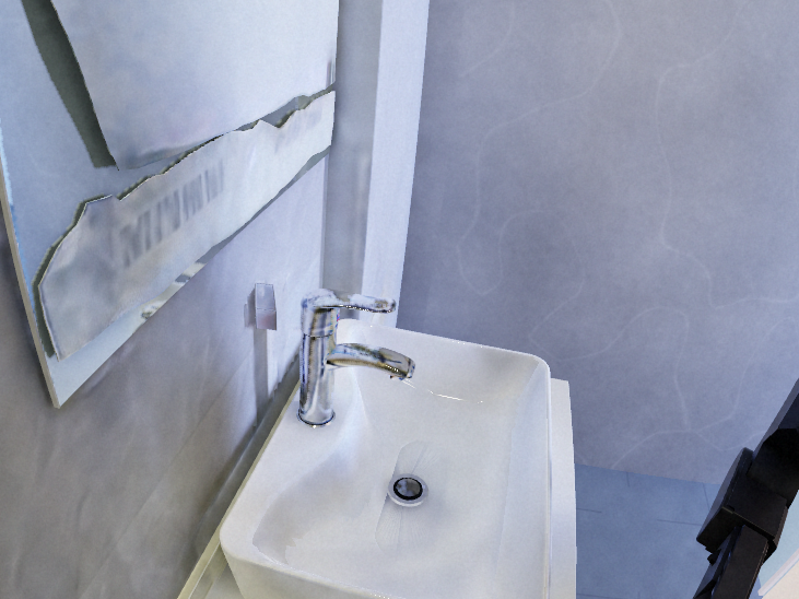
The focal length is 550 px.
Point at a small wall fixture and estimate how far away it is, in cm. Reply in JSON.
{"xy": [262, 291], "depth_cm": 62.5}
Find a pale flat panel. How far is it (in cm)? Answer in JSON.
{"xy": [91, 271], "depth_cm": 31.9}
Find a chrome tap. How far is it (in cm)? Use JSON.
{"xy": [319, 308], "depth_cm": 61.5}
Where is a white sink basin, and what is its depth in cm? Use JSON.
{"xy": [489, 509], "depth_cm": 71.4}
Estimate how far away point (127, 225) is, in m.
0.347
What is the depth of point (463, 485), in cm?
76.3
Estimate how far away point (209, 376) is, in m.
0.547
